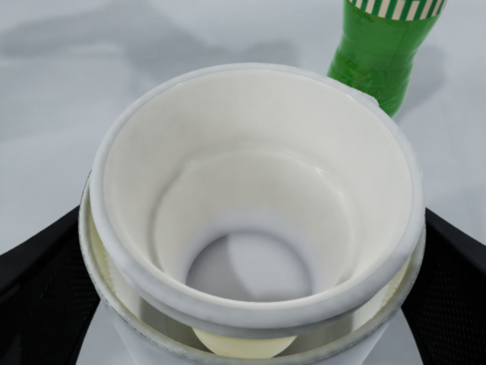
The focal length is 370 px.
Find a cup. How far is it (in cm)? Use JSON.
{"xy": [202, 218], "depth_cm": 13.7}
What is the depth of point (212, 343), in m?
0.122
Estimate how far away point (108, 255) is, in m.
0.102
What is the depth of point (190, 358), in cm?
6.7
